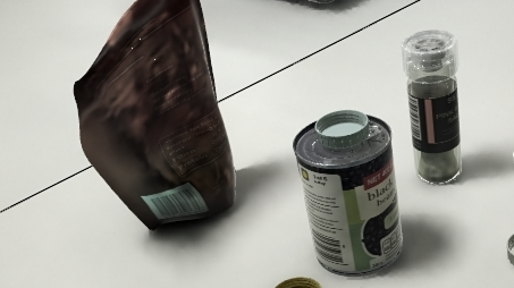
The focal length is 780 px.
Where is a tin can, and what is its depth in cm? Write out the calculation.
Location: (370, 243)
Opposite edges: (305, 202), (396, 191)
Apparent size = √((396 - 305)² + (202 - 191)²) = 92 px
Physical size ≈ 7.1 cm
Depth = focal length × physical size / apparent size = 780 × 7.1 / 92 = 60.2 cm
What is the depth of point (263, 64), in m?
0.98
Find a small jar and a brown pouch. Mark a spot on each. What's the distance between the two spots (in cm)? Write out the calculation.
Small jar: pixel (429, 120), depth ≈ 66.6 cm
Brown pouch: pixel (173, 140), depth ≈ 67.3 cm
Difference across the image ≈ 22.2 cm
Depth difference = 67.3 - 66.6 = 0.7 cm
Distance = √(difference across the image² + depth difference²) = √(22.2² + 0.7²) = 22.2 cm
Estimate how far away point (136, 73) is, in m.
0.62
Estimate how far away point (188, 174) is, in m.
0.69
